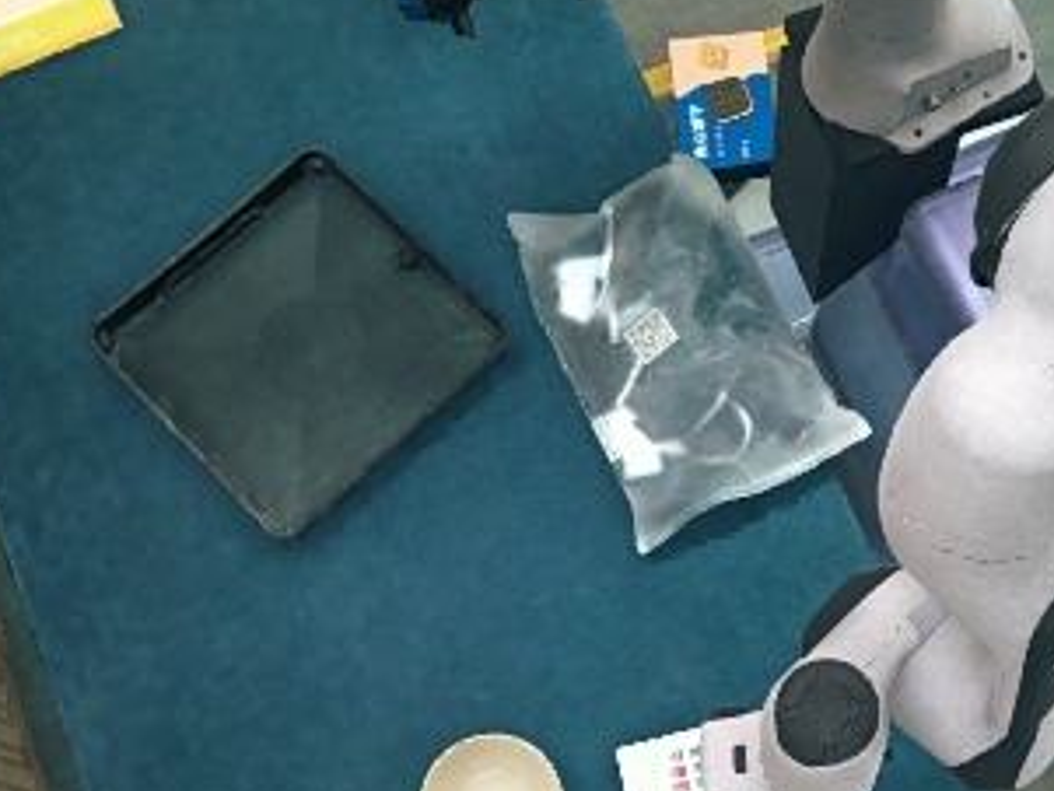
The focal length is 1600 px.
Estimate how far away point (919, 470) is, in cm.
83.6
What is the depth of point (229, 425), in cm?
145.8
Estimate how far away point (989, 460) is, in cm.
79.3
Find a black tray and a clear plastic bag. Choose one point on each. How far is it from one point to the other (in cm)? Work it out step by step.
Black tray: at (257, 383), depth ≈ 147.0 cm
Clear plastic bag: at (677, 344), depth ≈ 140.9 cm
Difference in the image plane ≈ 39.0 cm
Depth difference = 147.0 - 140.9 = 6.1 cm
Straight-line distance = √(difference in the image plane² + depth difference²) = √(39.0² + 6.1²) = 39.5 cm
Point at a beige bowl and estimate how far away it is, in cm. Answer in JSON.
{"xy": [502, 789], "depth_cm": 137.1}
